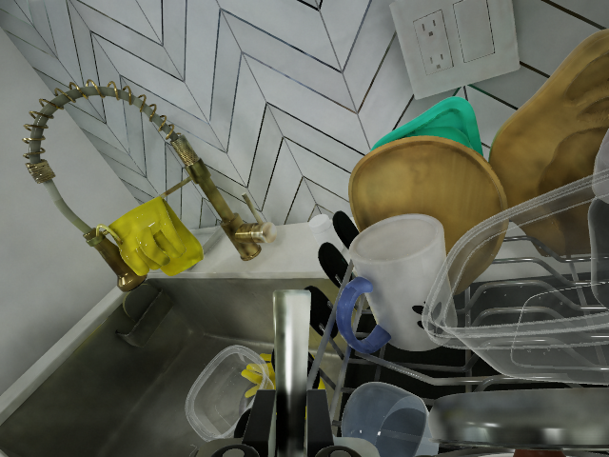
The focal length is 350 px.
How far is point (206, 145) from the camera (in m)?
0.718
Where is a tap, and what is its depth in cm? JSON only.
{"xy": [193, 168], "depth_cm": 61.5}
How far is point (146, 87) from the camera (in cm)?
68.6
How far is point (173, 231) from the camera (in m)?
0.597
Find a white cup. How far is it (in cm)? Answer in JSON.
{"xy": [384, 256], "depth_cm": 29.0}
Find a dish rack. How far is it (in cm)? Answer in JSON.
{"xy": [334, 260], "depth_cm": 37.5}
